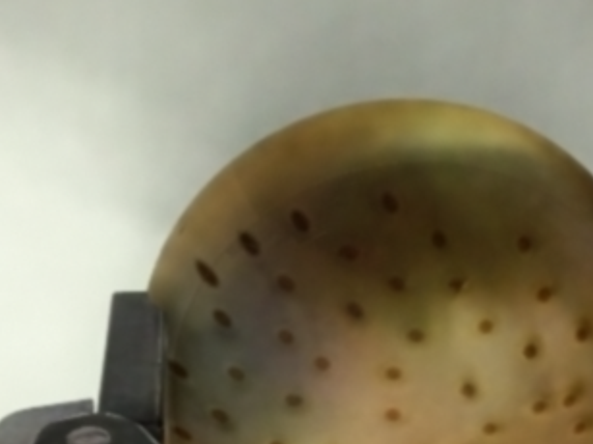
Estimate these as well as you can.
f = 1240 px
Prompt: Which one is less deep in the scene, the spot at pixel 265,207 or the spot at pixel 310,20? Tell me briefly.
Response: Looks like the spot at pixel 265,207.

Prompt: How far away from the viewer does the spot at pixel 393,354 sit? Roughly is fine. Tell me briefly.
Response: 6 inches, roughly.

Prompt: The spot at pixel 524,89 is how far from the camera? Roughly is fine. Tell me briefly.
Response: 8 inches or so.

Prompt: Given the spot at pixel 590,143 and the spot at pixel 111,334, return the one farther from the camera. Tell me briefly.
Response: The more distant is the spot at pixel 590,143.

Prompt: Estimate the distance from the camera to the spot at pixel 20,251. Roughly is fine. Tell me briefly.
Response: Roughly 8 inches from the viewpoint.

